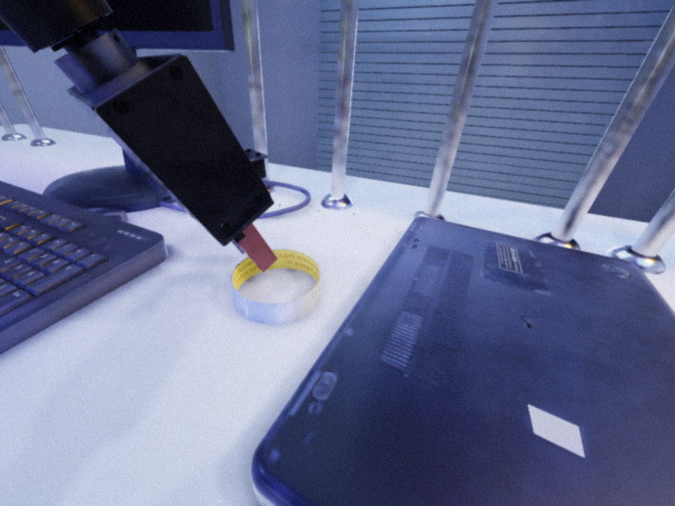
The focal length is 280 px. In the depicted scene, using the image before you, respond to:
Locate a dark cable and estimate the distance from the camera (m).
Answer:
[305, 204], 0.416 m

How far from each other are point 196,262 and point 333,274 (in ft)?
0.495

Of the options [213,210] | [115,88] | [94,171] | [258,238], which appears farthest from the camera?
[94,171]

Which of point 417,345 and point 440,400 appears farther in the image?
point 417,345

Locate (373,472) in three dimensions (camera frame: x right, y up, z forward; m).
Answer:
(0.015, -0.099, 0.126)

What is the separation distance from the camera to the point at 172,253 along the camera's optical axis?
0.306 metres

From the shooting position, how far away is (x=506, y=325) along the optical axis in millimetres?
212

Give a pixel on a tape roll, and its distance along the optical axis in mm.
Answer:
(258,312), 220 mm

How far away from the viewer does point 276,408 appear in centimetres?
17.0

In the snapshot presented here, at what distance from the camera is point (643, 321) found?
22.6 cm

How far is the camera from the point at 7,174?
0.495 m

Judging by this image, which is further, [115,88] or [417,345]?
[417,345]

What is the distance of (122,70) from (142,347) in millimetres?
180

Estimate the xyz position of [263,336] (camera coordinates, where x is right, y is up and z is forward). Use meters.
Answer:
(-0.059, -0.066, 0.216)

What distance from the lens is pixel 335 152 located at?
407mm

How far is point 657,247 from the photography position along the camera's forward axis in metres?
0.332

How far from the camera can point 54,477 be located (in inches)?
5.16

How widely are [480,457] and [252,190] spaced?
7.14 inches

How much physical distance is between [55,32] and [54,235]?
259mm
